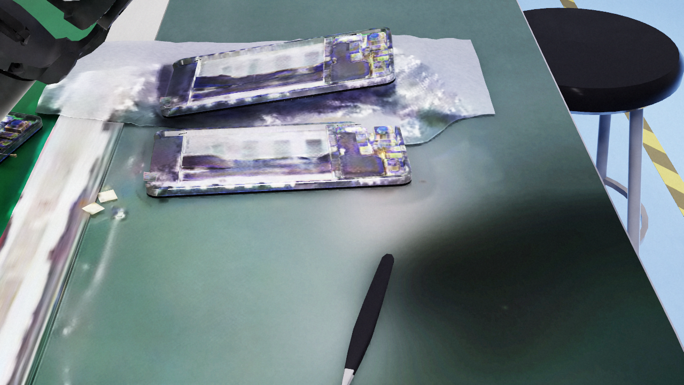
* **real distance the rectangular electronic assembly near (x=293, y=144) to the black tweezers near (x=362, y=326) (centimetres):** 18.8
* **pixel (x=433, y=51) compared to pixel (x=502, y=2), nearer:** pixel (x=433, y=51)
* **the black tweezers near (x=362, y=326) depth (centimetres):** 46.7
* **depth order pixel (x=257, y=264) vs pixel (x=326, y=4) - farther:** pixel (x=326, y=4)
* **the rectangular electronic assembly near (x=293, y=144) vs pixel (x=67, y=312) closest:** pixel (x=67, y=312)
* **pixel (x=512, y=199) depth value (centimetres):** 57.2
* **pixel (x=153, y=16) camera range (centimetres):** 81.2
